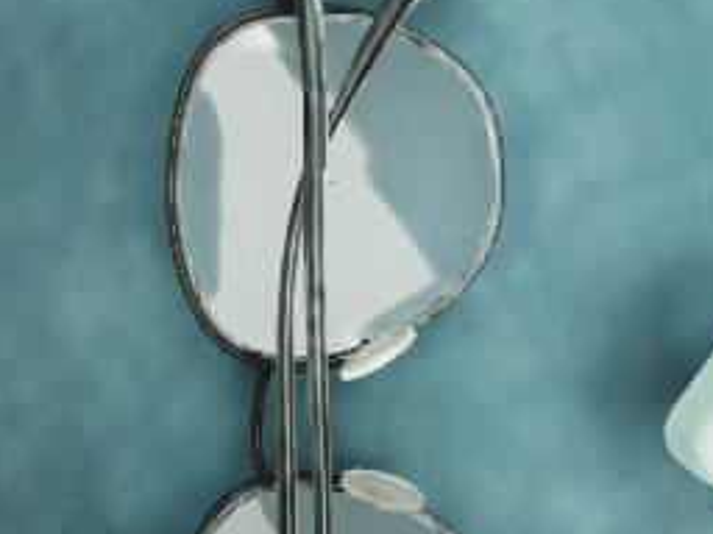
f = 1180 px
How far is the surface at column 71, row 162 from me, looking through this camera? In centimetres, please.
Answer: 17.4 cm
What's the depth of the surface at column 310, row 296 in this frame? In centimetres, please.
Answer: 15.4 cm
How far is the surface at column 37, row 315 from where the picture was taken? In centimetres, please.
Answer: 17.4 cm
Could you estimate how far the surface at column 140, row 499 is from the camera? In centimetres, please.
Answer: 17.6 cm
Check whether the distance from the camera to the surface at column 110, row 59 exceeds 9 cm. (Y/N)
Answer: Y
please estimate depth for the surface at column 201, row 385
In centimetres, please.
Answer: 17.6 cm
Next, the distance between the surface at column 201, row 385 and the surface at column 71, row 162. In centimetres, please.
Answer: 3.8 cm
